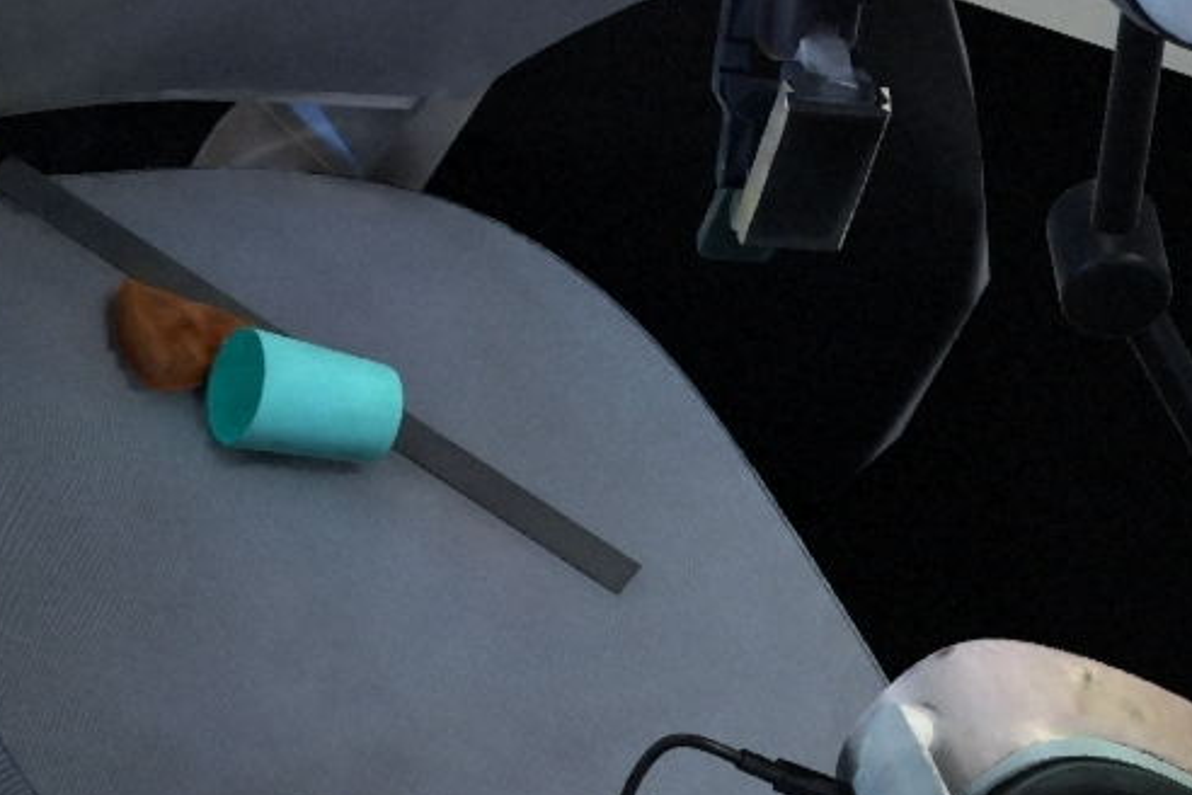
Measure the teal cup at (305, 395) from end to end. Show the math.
Real size ≈ 7.9 cm
Edges: (208, 383), (401, 407)
Size in pixels = √((401 - 208)² + (407 - 383)²) = 194 px
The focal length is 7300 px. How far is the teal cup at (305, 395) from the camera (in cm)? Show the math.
Depth = focal length × real size / size in pixels = 7300 × 7.9 / 194 = 297.3 cm
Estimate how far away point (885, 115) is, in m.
2.035
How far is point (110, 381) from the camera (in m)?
2.925
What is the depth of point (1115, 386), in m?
4.080
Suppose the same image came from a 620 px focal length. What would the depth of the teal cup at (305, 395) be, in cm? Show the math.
Depth = focal length × real size / size in pixels = 620 × 7.9 / 194 = 25.2 cm
